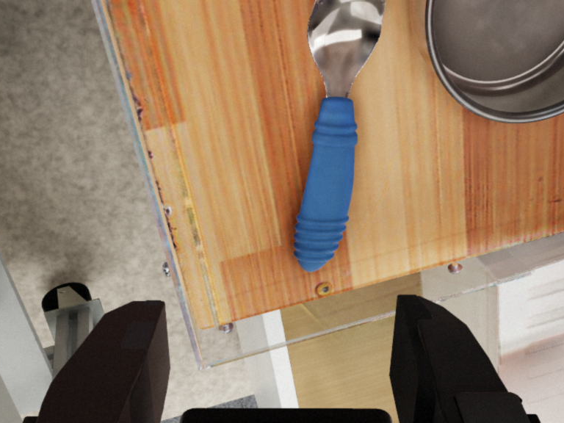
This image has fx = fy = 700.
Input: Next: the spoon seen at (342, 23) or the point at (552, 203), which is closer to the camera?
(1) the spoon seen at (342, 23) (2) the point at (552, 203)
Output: 1
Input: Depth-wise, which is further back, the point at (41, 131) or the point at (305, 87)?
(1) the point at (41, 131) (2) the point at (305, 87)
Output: 1
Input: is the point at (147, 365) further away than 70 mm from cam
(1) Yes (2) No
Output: 1
